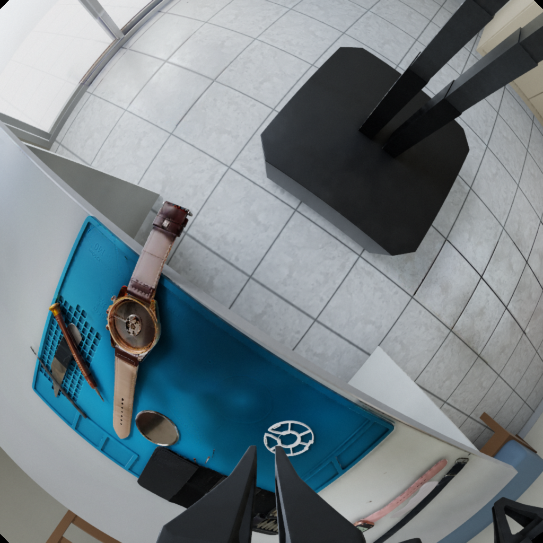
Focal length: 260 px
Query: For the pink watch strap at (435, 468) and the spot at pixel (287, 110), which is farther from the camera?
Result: The spot at pixel (287, 110).
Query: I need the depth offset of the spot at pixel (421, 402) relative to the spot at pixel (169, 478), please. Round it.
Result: 0.41 metres.
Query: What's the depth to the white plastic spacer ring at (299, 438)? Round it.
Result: 0.21 metres.
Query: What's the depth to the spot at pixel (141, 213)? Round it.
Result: 0.93 metres.
